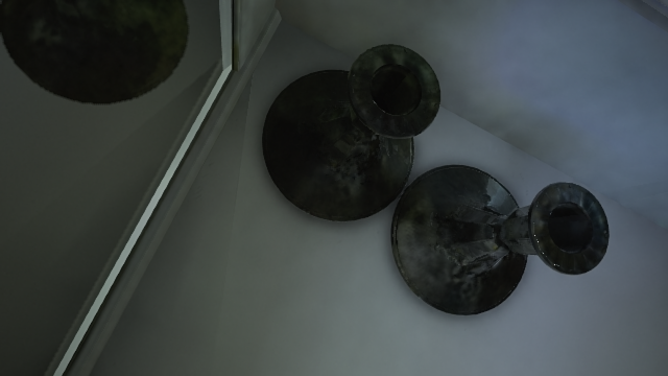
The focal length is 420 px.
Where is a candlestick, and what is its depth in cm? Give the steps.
Position in the image: (471, 248)
Edge pixels: (390, 228), (600, 262)
Span in the image = √((600 - 390)² + (262 - 228)²) = 213 px
True span ≈ 10.6 cm
Depth = focal length · true span / span in the image = 420 · 10.6 / 213 = 20.9 cm
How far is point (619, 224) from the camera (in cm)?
29.4
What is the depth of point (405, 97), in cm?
18.2
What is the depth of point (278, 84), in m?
0.250
